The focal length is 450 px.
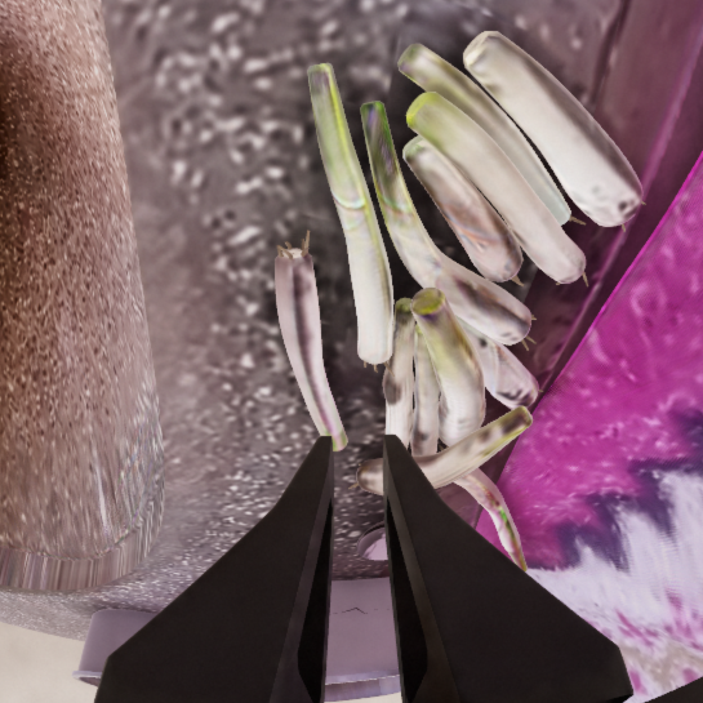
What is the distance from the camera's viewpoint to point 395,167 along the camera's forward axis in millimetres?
87

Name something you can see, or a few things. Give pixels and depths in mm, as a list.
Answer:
- thick stalk (497, 59): 69 mm
- straight white stalk (329, 111): 77 mm
- curved stalk (465, 297): 105 mm

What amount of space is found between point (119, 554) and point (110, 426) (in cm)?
7.8

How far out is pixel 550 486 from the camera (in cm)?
16.5

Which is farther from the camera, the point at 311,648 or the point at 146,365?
the point at 146,365

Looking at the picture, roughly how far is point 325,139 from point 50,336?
1.002ft

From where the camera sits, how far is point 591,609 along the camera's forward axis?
172 mm

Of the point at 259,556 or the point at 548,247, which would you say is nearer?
the point at 259,556

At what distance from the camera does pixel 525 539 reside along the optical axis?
7.78 inches

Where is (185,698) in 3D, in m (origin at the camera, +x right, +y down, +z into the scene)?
(-0.016, 0.035, 0.034)

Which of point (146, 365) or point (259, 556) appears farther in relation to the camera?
point (146, 365)

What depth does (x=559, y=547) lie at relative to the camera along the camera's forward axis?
0.188 meters

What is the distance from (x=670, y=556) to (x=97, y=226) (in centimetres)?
33.4

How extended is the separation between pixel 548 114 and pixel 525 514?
168 mm

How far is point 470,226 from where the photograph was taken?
0.093 m

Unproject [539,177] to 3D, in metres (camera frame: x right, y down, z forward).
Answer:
(0.043, -0.039, 0.090)

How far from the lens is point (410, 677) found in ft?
0.248

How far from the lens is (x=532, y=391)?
0.431ft
